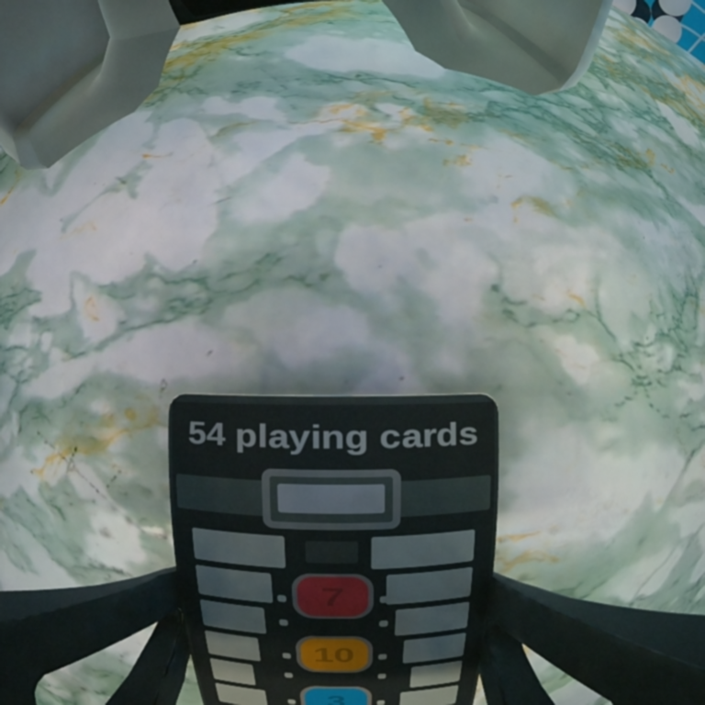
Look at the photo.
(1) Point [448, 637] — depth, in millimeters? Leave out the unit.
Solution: 60
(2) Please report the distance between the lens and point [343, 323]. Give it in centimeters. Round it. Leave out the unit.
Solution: 12
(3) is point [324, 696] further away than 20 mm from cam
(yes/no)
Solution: yes
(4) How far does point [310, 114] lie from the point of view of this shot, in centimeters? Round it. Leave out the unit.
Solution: 13
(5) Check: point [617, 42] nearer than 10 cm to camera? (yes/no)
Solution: no
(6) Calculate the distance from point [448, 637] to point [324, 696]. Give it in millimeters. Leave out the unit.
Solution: 33
